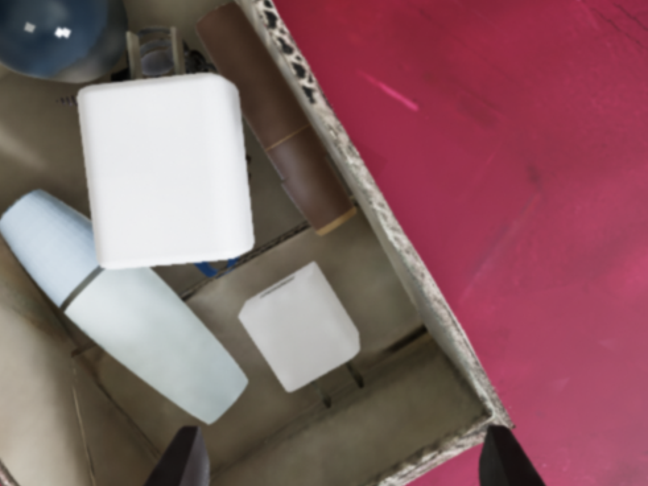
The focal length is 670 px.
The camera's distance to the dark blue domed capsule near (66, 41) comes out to 17.6 cm.
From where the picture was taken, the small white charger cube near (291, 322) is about 20.2 cm away.
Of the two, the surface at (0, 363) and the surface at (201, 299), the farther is the surface at (201, 299).
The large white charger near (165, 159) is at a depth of 17.8 cm.
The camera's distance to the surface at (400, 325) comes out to 22.1 cm.
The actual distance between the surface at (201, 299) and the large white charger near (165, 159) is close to 5.9 cm.
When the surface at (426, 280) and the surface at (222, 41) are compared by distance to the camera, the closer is the surface at (426, 280).
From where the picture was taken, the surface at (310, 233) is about 21.6 cm away.
